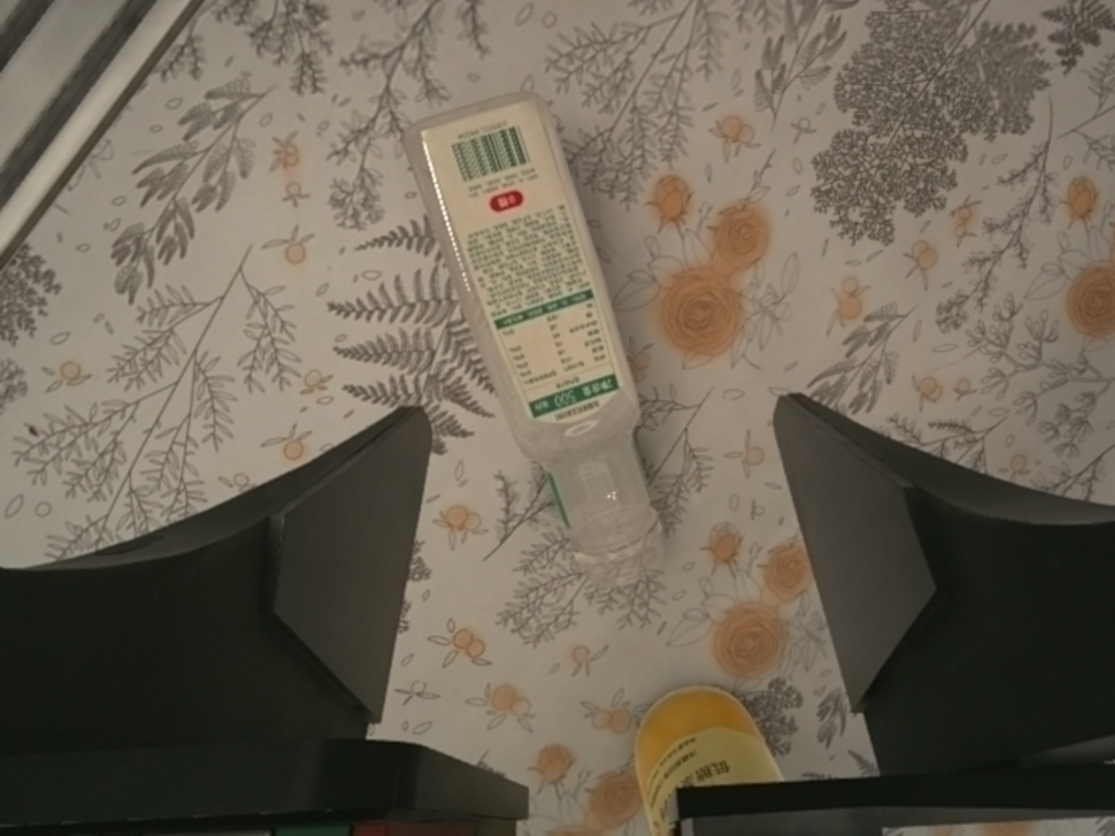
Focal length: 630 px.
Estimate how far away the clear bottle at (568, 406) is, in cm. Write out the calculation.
Actual span: about 20.1 cm
Edge pixels: (468, 105), (628, 584)
Span in pixels = sqrt((628 - 468)^2 + (584 - 105)^2) = 505 px
Depth = focal length * actual span / span in pixels = 630 * 20.1 / 505 = 25.1 cm
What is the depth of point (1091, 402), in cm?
34.3
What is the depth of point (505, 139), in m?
0.23
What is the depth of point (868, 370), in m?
0.32
